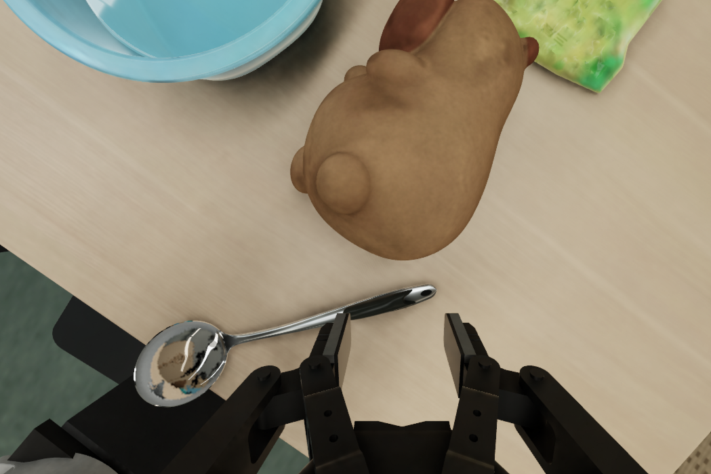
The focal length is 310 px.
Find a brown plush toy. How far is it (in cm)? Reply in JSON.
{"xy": [443, 124], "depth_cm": 18.2}
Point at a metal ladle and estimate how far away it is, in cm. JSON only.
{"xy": [181, 346], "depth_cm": 30.2}
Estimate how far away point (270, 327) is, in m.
0.32
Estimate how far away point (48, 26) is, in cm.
20.4
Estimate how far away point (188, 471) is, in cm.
8.3
